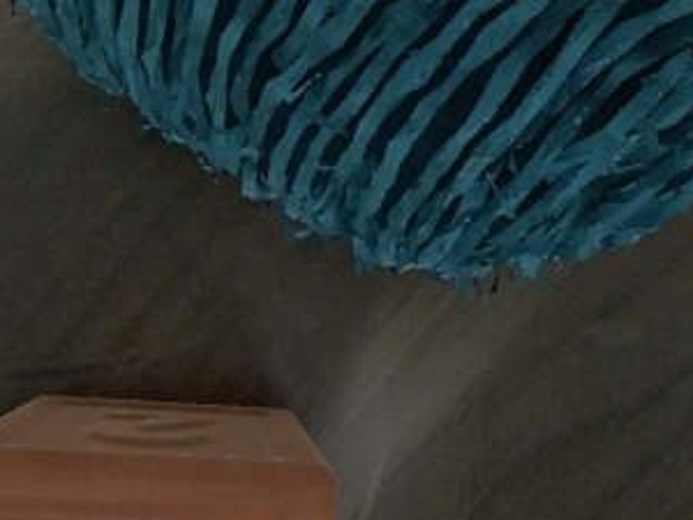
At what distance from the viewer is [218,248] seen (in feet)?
0.481

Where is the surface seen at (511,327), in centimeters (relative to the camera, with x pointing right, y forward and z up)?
(3.4, 15.8, -1.4)

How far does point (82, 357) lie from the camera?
0.460 ft

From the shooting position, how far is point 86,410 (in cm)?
12.8

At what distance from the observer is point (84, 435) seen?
105mm

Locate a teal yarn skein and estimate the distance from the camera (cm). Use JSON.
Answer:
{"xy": [430, 21], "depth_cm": 7.4}

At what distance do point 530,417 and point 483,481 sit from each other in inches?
0.66

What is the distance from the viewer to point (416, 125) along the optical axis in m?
0.078

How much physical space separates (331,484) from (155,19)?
6.3cm

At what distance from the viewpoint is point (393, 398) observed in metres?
0.152

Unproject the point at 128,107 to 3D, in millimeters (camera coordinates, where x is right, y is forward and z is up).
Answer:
(-47, 145, 33)

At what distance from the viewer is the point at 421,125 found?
7.8 cm

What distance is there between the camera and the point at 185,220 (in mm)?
146
